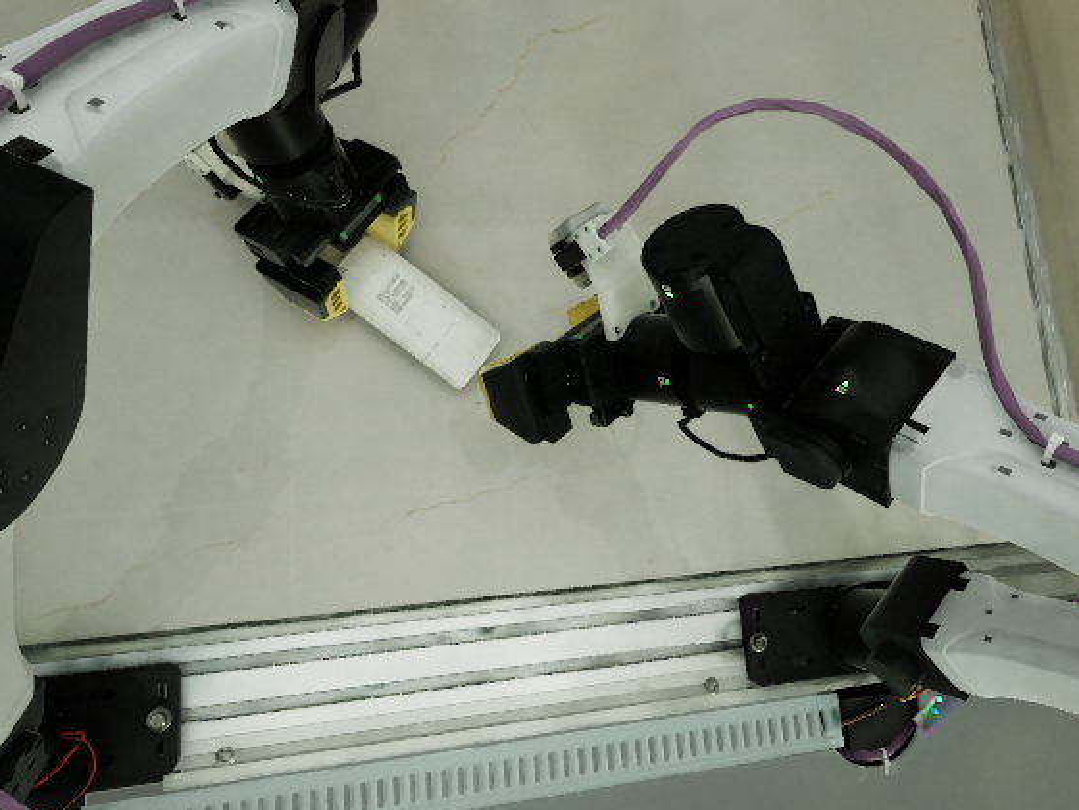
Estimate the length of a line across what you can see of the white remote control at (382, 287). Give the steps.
Actual size ≈ 9.4 cm
Edges: (344, 258), (444, 335)
Size in pixels = √((444 - 344)² + (335 - 258)²) = 126 px
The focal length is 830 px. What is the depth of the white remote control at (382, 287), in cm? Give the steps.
Distance = focal length · actual size / size in pixels = 830 · 9.4 / 126 = 61.9 cm
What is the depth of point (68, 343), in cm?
27.2
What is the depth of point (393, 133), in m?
0.681
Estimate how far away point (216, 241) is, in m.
0.628
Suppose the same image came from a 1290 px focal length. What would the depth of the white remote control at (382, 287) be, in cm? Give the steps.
Distance = focal length · actual size / size in pixels = 1290 · 9.4 / 126 = 96.2 cm
